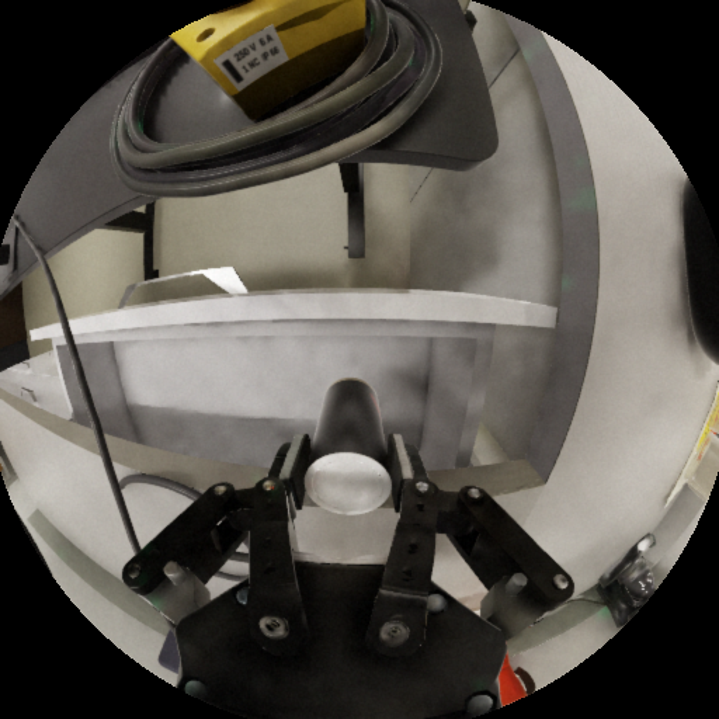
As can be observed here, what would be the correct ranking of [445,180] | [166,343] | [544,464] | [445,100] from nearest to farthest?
[445,100] < [544,464] < [166,343] < [445,180]

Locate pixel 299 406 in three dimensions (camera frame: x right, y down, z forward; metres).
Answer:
(-0.084, 0.066, 0.356)

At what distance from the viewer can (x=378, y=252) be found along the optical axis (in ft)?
3.12

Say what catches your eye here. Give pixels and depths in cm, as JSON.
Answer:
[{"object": "black spice jar", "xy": [346, 421], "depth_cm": 12.7}]

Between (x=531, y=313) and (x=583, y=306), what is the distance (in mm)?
41

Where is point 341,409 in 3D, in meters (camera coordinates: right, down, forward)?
(-0.010, 0.027, 0.140)

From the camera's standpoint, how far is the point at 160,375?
13.61 inches

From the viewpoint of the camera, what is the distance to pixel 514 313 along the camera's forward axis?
157 mm

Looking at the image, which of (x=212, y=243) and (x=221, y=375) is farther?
(x=212, y=243)

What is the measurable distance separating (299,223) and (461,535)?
1069 mm

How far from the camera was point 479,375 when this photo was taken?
0.20 meters

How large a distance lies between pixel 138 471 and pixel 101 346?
32.7cm

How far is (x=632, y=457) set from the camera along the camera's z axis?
153 mm

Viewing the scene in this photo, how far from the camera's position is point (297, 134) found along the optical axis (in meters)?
0.08

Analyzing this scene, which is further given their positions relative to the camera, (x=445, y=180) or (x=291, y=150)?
(x=445, y=180)

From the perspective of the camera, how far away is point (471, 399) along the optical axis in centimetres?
20.8

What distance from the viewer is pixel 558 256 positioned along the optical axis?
174mm

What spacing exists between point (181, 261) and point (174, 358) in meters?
0.93
